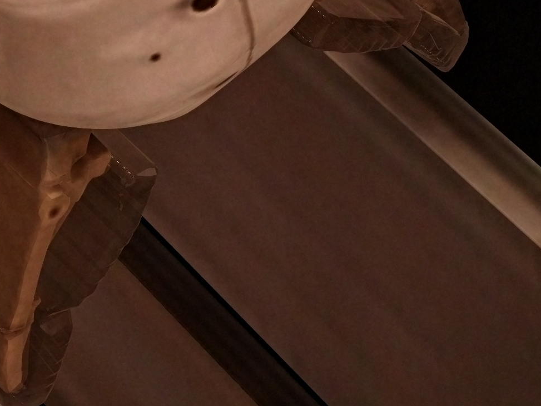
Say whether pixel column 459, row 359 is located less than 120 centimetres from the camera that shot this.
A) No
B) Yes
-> B)
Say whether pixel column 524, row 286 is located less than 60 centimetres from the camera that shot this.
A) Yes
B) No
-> A)
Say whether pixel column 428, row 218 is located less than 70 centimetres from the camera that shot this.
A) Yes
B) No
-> A)
